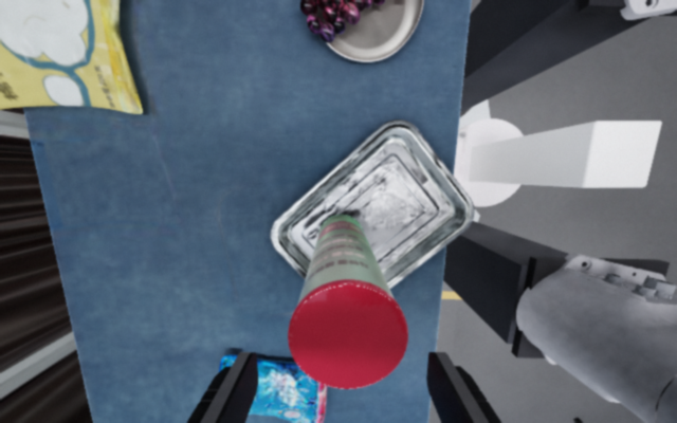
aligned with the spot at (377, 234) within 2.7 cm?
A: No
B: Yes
A

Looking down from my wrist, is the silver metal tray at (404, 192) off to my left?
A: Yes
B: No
B

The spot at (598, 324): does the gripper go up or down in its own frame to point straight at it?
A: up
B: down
B

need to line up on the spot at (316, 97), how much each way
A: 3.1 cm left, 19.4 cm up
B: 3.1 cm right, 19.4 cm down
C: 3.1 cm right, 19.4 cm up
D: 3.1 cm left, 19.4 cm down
A

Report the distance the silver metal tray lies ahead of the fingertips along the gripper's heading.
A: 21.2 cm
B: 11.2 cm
A

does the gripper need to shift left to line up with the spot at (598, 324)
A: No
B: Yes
A

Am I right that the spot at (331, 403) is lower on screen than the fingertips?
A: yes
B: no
A

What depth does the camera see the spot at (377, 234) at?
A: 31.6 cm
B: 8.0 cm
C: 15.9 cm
A

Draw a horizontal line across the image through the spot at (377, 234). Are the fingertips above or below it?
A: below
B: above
A

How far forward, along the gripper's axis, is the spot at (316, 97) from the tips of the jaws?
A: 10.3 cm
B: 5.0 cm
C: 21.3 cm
C

